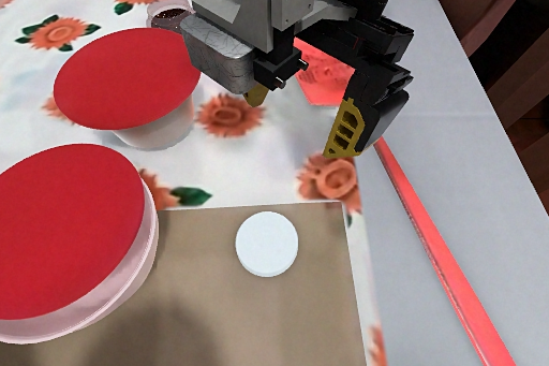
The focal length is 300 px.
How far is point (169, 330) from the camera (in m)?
0.24
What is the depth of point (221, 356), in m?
0.23
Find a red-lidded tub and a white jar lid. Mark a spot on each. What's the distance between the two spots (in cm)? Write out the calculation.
Red-lidded tub: at (13, 245), depth ≈ 19.9 cm
White jar lid: at (271, 258), depth ≈ 25.9 cm
Offset in the image plane ≈ 17.3 cm
Depth offset = 25.9 - 19.9 = 6.0 cm
Straight-line distance = √(offset in the image plane² + depth offset²) = √(17.3² + 6.0²) = 18.3 cm
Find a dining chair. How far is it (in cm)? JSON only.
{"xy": [548, 68], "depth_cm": 31.4}
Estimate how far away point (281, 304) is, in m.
0.25
